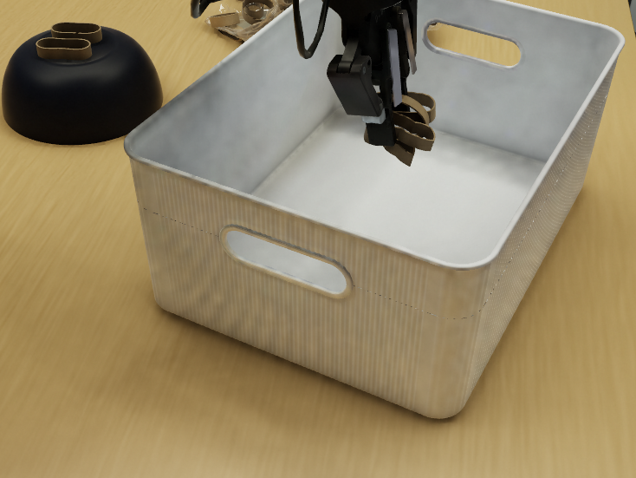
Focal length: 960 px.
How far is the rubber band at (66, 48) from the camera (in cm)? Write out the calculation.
True size ≈ 5.5 cm
Edges: (36, 47), (91, 49)
Size in pixels = sqrt((91 - 36)^2 + (49 - 47)^2) = 55 px
Depth = focal length * true size / size in pixels = 960 * 5.5 / 55 = 96.0 cm
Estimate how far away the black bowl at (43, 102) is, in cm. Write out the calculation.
True size ≈ 16.1 cm
Edges: (1, 91), (160, 80)
Size in pixels = sqrt((160 - 1)^2 + (91 - 80)^2) = 159 px
Depth = focal length * true size / size in pixels = 960 * 16.1 / 159 = 97.2 cm
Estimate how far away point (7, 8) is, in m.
1.205
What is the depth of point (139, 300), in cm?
80.1
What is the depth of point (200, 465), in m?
0.674
